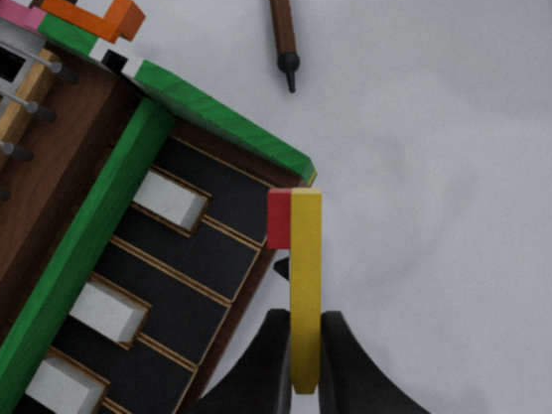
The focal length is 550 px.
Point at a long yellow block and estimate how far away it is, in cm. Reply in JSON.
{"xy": [286, 215], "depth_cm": 14.4}
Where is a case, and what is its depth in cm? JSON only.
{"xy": [74, 92], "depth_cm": 21.3}
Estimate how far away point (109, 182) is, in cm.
20.9
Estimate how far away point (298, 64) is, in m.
0.31
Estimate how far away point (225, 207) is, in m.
0.23
